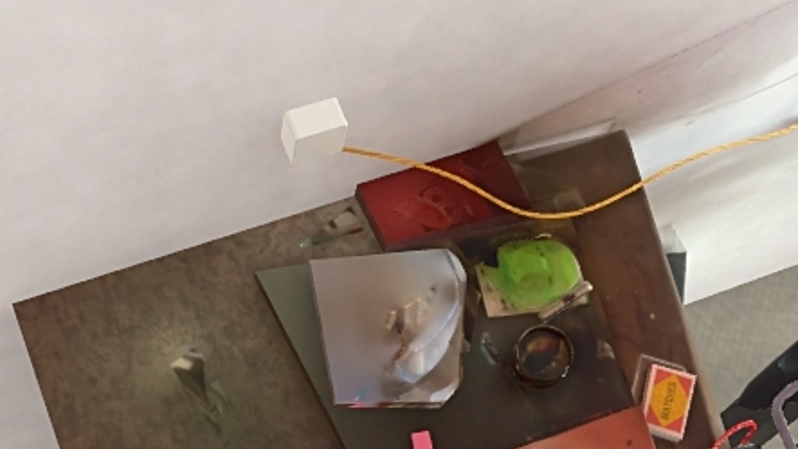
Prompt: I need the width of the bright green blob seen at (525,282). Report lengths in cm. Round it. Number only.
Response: 7

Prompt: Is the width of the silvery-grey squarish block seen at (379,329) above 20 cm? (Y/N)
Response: N

